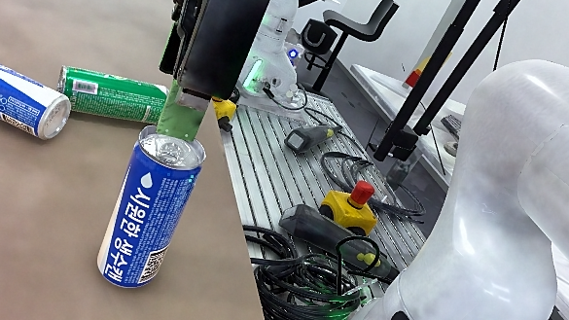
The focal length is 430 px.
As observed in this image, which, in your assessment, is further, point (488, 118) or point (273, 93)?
point (273, 93)

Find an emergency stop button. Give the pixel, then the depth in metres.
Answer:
[350, 218], 0.751 metres

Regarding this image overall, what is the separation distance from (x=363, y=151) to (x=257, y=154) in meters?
0.364

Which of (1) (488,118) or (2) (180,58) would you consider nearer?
(2) (180,58)

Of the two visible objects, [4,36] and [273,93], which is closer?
[4,36]

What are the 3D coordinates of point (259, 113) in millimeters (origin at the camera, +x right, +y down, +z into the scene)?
(-64, -116, 1063)

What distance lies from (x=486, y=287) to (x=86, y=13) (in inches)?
31.11

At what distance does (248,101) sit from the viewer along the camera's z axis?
3.507ft

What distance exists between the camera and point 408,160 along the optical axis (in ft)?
5.007

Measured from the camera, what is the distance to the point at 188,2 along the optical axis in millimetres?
226

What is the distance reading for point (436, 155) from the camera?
3.408 feet

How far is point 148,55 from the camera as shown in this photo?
75.5cm

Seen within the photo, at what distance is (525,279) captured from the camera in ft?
1.159

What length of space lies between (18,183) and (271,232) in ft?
1.178

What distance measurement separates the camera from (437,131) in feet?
3.965

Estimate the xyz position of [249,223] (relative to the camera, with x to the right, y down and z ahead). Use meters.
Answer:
(-0.057, 0.102, 0.695)

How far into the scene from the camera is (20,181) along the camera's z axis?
0.393 m

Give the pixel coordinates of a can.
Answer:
(125,261)

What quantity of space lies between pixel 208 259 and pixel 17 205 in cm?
18.1
